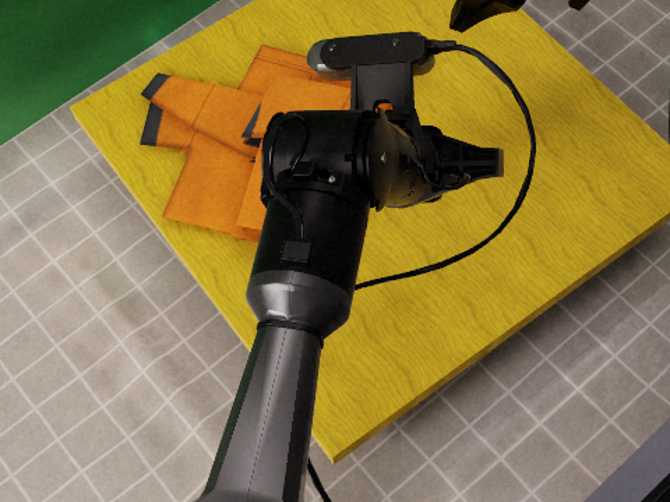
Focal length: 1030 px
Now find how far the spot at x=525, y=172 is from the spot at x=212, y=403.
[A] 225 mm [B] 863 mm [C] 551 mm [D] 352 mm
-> D
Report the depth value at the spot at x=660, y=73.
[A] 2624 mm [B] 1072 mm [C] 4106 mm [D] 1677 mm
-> B
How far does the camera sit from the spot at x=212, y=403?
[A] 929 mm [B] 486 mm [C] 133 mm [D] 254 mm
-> A
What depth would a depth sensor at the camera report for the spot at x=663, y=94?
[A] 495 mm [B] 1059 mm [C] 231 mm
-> B
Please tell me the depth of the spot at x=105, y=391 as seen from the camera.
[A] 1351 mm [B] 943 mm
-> B
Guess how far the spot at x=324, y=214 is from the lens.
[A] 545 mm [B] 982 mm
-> A
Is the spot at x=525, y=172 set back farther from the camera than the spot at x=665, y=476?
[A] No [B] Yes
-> B
